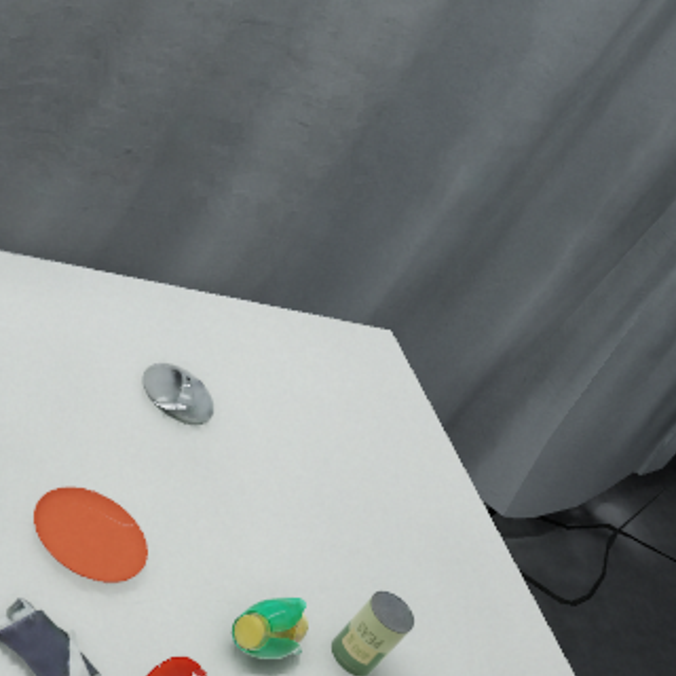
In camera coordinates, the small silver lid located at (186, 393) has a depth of 145 cm.
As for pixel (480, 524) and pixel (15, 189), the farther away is pixel (15, 189).
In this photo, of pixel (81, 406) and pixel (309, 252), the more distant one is pixel (309, 252).
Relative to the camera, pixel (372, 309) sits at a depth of 245 cm.
